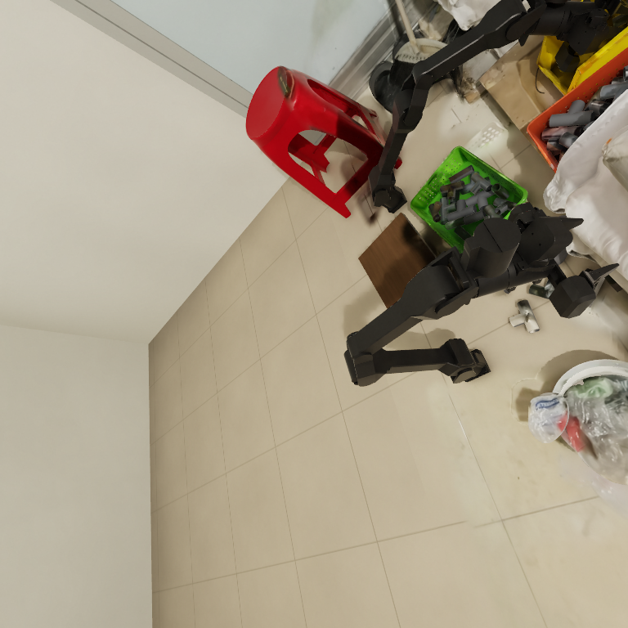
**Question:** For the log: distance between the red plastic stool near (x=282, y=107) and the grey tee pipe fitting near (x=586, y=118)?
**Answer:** Looks like 73.6 centimetres.

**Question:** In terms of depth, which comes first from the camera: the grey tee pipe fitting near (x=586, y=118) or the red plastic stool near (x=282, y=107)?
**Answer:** The grey tee pipe fitting, I think.

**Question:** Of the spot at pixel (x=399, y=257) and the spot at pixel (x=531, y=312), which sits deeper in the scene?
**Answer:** The farther one is the spot at pixel (x=399, y=257).

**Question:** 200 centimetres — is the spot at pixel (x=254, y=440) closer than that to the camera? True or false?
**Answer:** true

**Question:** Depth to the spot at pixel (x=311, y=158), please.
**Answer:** Somewhere near 153.2 centimetres.

